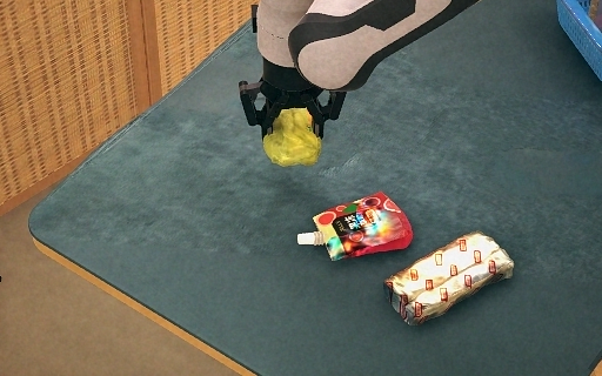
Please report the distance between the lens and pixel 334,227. 1.89 meters
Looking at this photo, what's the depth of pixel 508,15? 2.21 meters
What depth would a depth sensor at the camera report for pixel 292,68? 1.77 meters
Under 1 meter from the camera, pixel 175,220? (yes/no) no
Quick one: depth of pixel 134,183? 1.97 meters
